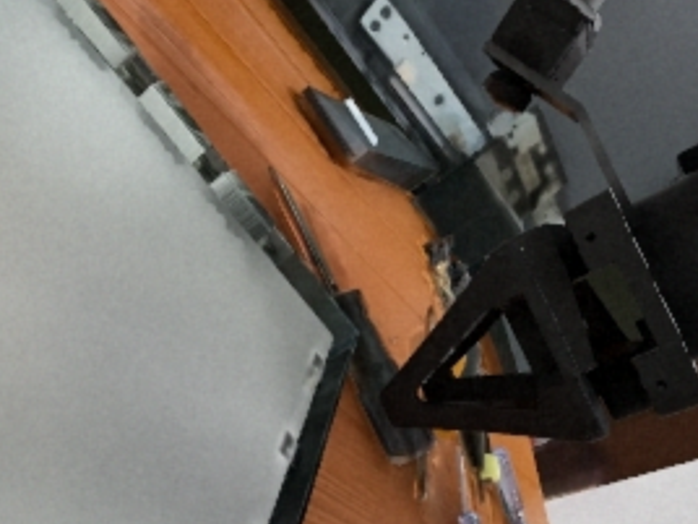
<question>How far is the small purple screwdriver at (516, 512) from me, looking through this camera, in cm?</question>
<answer>Somewhere near 31.0 centimetres.</answer>
<question>Answer this for the image: the purple clear handled screwdriver at (467, 520) closer to the camera than pixel (243, 465)?</question>
<answer>No</answer>
<question>What's the depth of pixel (556, 407) in this frame, in cm?</question>
<answer>Looks like 18.2 centimetres.</answer>
<question>What's the depth of pixel (1, 50) in this frame, in cm?</question>
<answer>The depth is 15.5 centimetres.</answer>
<question>What distance separates the purple clear handled screwdriver at (467, 520) from the small purple screwdriver at (516, 512), in cm?</question>
<answer>About 6.7 centimetres, straight-line.</answer>
<question>From this vantage point, how far off is pixel (311, 460), in cm?</question>
<answer>It's about 16.6 centimetres away.</answer>
<question>How far into the scene is pixel (217, 306), counting from the camera, in cm?</question>
<answer>It's roughly 17.0 centimetres from the lens.</answer>
